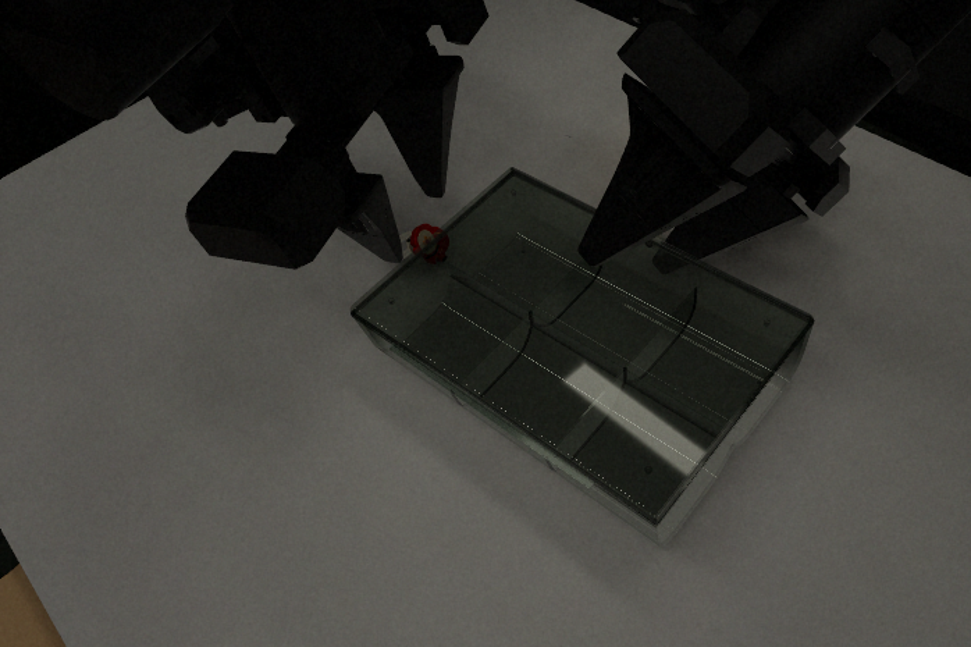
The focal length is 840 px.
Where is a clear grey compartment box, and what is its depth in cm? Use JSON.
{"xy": [650, 344], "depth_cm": 37.0}
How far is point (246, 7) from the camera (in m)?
0.336
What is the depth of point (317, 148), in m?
0.380
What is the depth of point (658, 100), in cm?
31.2
